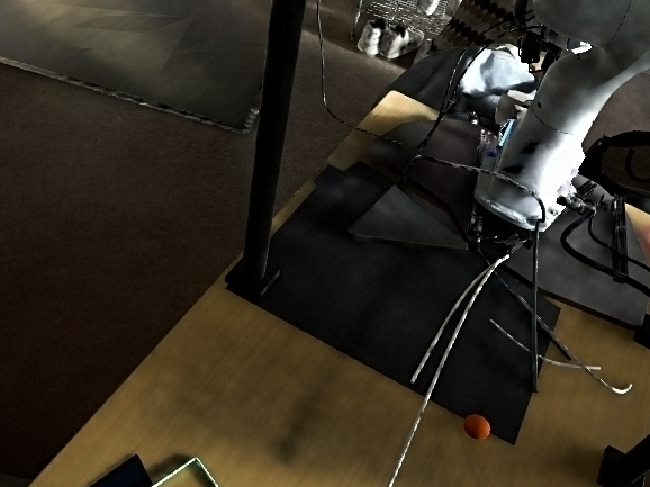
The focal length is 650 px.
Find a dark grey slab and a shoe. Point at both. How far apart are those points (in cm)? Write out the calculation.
Dark grey slab: at (378, 227), depth ~ 108.8 cm
Shoe: at (406, 41), depth ~ 285.5 cm
Offset in the image plane ~ 91.4 cm
Depth offset = 285.5 - 108.8 = 176.7 cm
Total distance = sqrt(offset in the image plane**2 + depth offset**2) = sqrt(91.4**2 + 176.7**2) = 198.9 cm
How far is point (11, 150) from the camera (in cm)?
200.5
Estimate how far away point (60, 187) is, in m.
1.958
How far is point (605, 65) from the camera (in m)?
1.014
